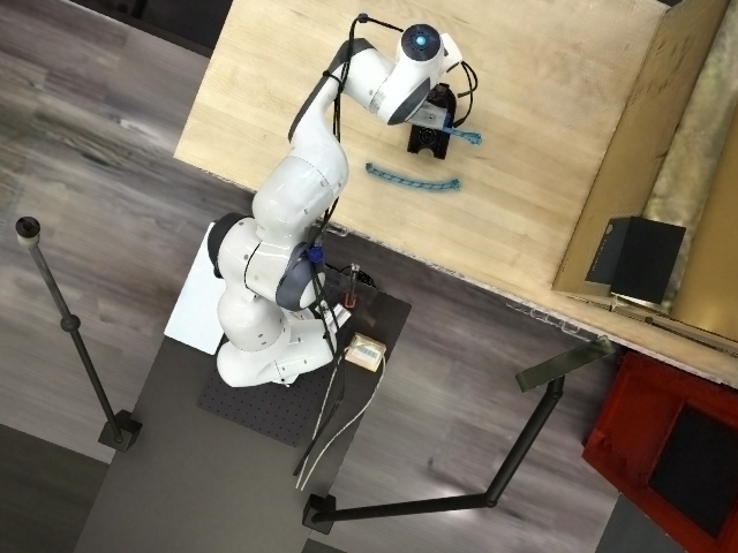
<question>Depth order question: does point [281, 232] come after the small carton near [360, 357] going away from the camera? Answer in JSON.</question>
<answer>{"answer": false}</answer>
<question>What distance is the black bin near [415, 143] from the camera at in metres? Answer in JSON.</question>
<answer>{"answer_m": 1.55}</answer>
<question>Can you tell how far point [409, 334] is from the camera in metres? Answer in JSON.</question>
<answer>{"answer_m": 2.45}</answer>
<question>Need to know the nearer one: point [420, 316] or point [567, 77]. Answer in JSON.</question>
<answer>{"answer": "point [567, 77]"}</answer>
